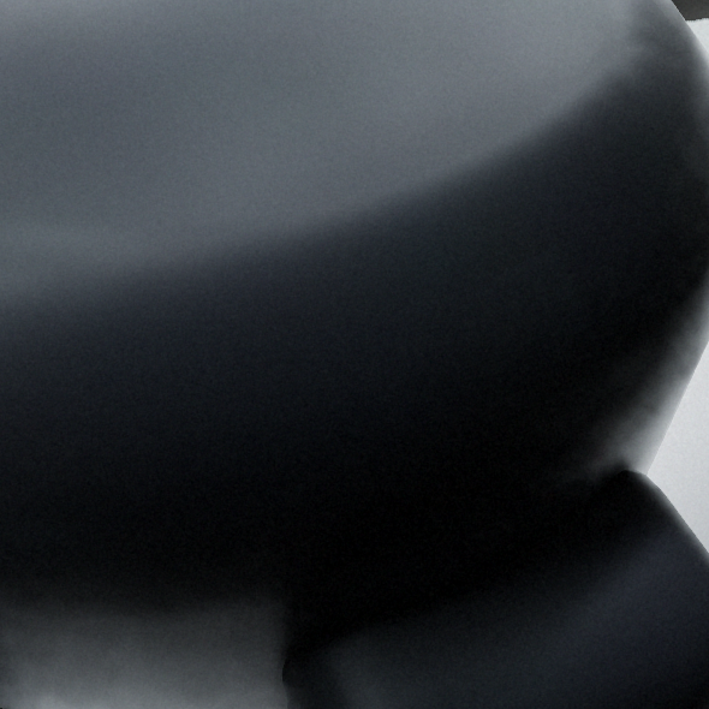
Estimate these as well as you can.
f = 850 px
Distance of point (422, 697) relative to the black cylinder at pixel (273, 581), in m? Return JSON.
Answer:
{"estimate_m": 0.008}
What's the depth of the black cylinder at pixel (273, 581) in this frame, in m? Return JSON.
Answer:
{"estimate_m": 0.034}
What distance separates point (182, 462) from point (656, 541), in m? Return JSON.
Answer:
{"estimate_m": 0.023}
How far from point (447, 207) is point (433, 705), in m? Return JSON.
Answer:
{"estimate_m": 0.021}
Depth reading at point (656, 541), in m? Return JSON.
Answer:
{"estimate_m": 0.040}
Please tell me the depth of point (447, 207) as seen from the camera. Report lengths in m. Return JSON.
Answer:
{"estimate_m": 0.035}
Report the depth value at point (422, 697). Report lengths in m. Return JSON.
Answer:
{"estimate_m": 0.036}
